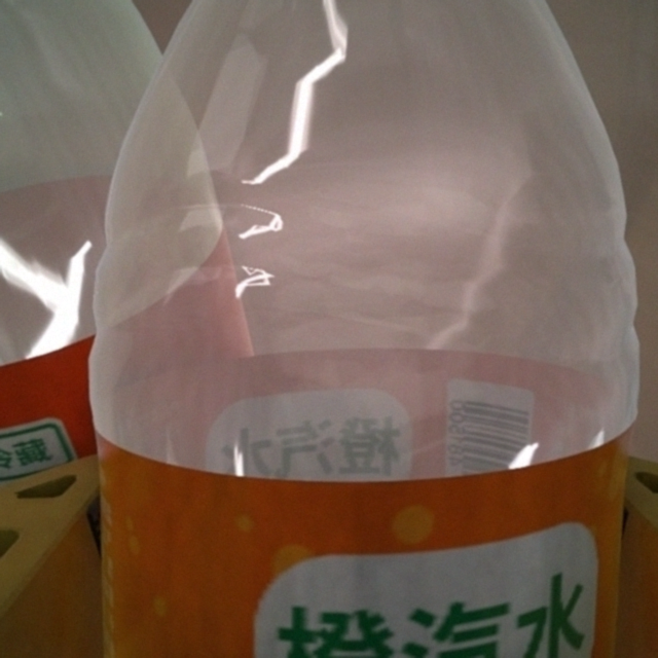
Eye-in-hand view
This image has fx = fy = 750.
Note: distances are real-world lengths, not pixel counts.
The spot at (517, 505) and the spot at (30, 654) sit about 44 mm from each other.
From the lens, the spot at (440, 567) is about 58 mm away.
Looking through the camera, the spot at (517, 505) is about 58 mm away.
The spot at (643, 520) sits 74 mm from the camera.
